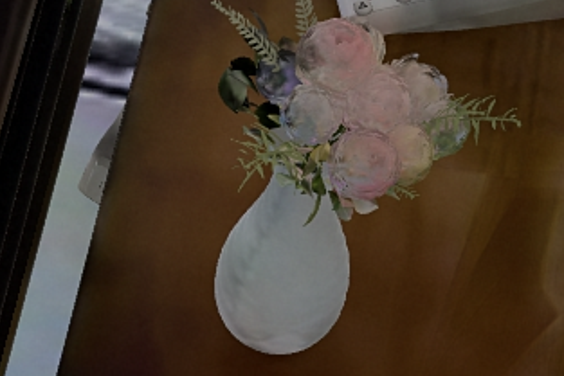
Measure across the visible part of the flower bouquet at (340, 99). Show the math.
True size ≈ 14.2 cm
Opposite edges: (281, 186), (383, 37)
Size in the image = √((383 - 281)² + (186 - 37)²) = 181 px
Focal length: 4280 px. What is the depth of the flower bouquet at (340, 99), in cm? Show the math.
Distance from the camera = focal length · true size / size in the image = 4280 · 14.2 / 181 = 335.8 cm
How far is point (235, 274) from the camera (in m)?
3.312
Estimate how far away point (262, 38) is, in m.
3.179
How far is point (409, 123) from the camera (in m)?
3.147
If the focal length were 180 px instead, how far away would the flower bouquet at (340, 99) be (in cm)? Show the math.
Distance from the camera = focal length · true size / size in the image = 180 · 14.2 / 181 = 14.1 cm
